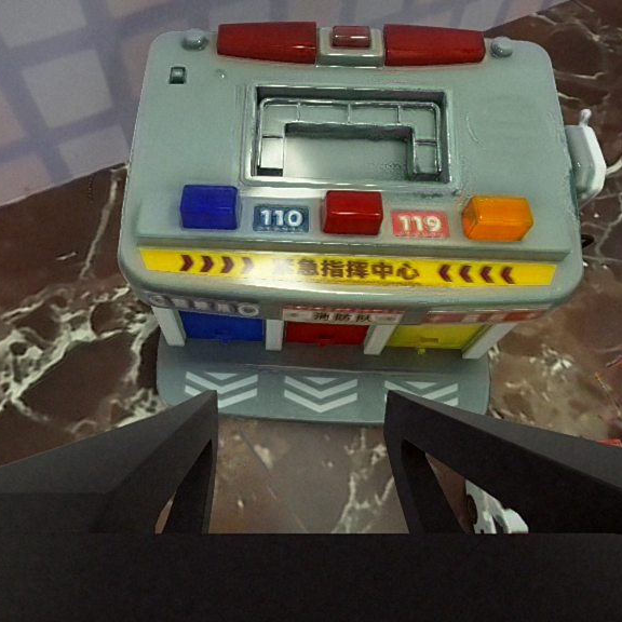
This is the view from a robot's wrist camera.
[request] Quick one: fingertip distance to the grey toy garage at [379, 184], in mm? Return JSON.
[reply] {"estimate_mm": 151}
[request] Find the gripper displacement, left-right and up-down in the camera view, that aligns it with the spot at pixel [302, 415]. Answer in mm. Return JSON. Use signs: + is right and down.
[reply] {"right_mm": 18, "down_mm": 106}
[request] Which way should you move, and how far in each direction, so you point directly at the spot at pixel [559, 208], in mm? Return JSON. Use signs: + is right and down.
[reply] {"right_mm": 140, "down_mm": -40}
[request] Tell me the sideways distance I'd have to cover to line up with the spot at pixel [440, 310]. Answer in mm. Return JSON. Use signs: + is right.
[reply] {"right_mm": 77}
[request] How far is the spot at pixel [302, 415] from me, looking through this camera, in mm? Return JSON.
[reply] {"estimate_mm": 311}
